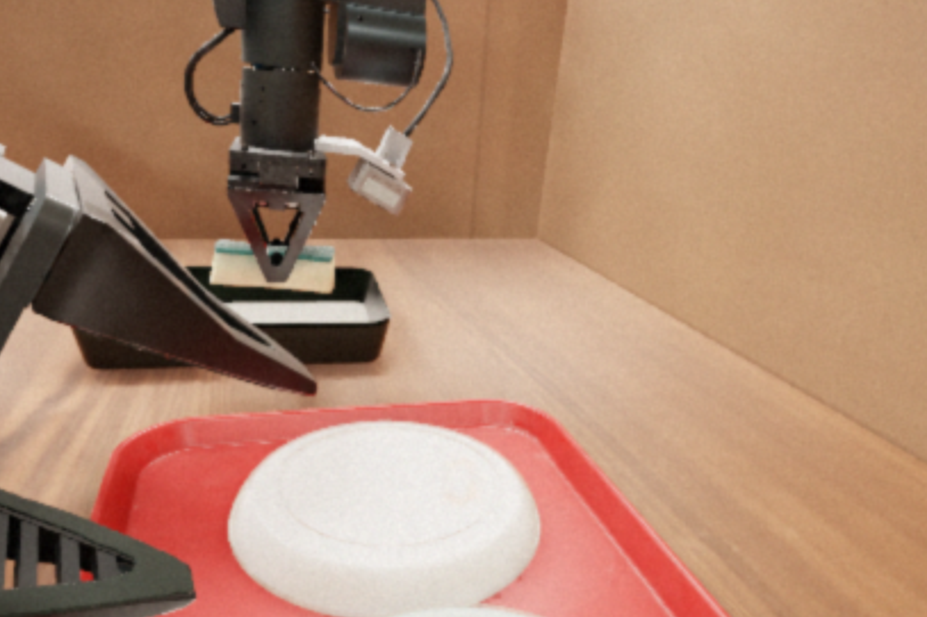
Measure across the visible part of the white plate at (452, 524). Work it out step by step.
Real size ≈ 16.9 cm
Edge pixels: (230, 543), (530, 493)
Size in pixels = sqrt((530 - 230)^2 + (543 - 493)^2) = 304 px
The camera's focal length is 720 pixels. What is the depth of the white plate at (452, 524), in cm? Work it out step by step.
Distance = focal length * real size / size in pixels = 720 * 16.9 / 304 = 40.0 cm
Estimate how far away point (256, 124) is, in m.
0.507
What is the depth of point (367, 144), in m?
1.076
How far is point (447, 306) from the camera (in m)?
0.833
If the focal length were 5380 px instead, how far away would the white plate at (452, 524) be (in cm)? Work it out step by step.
Distance = focal length * real size / size in pixels = 5380 * 16.9 / 304 = 299.1 cm
